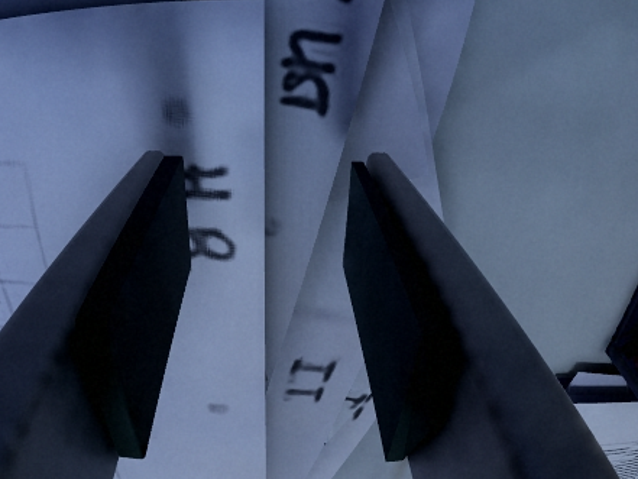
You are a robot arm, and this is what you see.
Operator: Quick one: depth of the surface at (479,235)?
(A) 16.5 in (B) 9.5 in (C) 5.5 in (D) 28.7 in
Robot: C
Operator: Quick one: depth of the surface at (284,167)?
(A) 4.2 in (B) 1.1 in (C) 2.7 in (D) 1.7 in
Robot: A
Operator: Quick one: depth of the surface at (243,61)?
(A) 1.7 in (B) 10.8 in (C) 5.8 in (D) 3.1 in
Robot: D
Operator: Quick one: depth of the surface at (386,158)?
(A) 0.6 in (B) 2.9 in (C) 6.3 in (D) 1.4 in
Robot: B
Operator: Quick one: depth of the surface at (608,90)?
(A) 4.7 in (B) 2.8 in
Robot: A
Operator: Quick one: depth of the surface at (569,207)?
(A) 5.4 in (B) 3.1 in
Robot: A
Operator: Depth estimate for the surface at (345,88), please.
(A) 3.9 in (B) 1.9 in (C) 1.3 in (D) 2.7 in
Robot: A
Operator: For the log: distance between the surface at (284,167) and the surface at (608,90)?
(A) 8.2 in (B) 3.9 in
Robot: B
